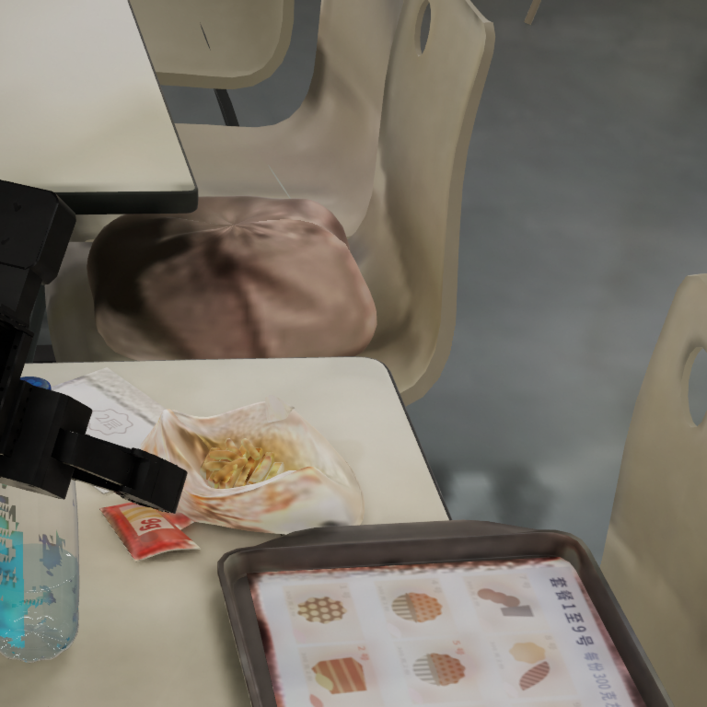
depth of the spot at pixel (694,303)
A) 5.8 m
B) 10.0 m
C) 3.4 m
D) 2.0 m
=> D
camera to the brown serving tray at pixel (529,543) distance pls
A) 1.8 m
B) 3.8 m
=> A
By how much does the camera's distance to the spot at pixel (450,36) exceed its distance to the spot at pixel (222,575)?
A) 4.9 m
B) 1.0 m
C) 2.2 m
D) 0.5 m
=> B
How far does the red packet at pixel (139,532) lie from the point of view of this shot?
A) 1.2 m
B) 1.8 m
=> B
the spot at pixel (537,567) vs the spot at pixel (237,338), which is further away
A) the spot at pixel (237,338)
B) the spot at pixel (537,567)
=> A
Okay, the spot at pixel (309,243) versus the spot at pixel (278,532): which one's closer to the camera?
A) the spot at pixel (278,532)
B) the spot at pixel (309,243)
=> A
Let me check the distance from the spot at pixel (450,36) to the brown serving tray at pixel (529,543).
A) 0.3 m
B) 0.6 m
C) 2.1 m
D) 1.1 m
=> D
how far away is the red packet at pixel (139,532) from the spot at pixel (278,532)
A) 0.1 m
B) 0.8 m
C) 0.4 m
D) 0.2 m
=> A
